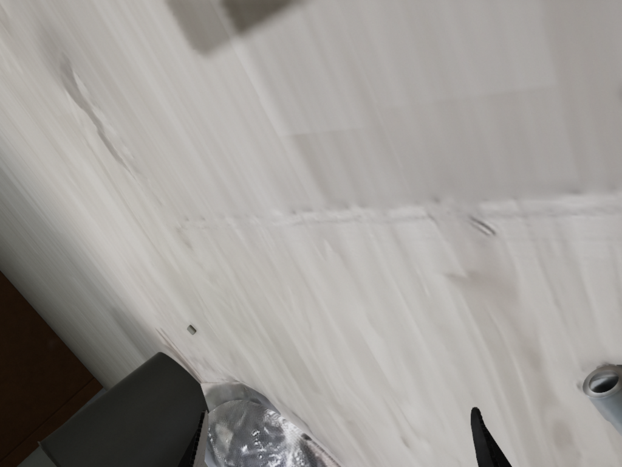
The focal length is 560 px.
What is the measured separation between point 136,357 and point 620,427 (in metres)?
1.275

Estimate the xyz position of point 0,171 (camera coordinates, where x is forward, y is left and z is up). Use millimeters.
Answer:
(1044, 578, 116)

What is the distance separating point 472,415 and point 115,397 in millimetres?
1039

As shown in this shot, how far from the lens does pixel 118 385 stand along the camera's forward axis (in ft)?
3.539

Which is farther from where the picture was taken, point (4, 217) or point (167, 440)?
point (4, 217)

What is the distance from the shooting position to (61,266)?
4.186ft

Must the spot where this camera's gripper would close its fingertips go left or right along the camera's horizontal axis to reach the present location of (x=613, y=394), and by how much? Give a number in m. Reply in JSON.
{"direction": "right", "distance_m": 0.145}

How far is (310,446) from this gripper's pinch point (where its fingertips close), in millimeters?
666

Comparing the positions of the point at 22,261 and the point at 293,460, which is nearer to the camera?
the point at 293,460

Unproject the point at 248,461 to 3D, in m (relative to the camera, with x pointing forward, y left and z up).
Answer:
(0.728, 0.082, -0.296)

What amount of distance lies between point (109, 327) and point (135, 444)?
45.5 cm

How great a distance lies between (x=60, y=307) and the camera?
1.797 meters

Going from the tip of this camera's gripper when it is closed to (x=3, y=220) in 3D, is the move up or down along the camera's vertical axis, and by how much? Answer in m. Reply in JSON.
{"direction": "up", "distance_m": 0.072}

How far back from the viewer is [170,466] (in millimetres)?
1025

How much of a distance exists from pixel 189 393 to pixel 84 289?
1.304 ft

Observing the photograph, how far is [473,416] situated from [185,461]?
6.0 cm

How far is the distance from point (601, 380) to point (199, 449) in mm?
261

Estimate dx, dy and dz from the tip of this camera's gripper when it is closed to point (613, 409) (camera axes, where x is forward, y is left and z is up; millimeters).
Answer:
(163, -147, -50)

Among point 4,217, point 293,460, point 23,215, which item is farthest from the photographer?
point 4,217

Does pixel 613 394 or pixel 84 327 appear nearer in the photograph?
pixel 613 394

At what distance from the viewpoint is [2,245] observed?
177.6cm

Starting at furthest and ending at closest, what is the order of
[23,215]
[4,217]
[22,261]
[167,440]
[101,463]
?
1. [22,261]
2. [4,217]
3. [23,215]
4. [167,440]
5. [101,463]

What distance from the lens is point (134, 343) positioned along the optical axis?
128.1 centimetres

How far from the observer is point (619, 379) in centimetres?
28.5

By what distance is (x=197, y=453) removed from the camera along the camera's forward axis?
10.9 cm

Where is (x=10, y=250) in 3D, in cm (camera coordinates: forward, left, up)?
(172.0, 92.5, -5.1)

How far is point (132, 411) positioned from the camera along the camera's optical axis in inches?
39.96
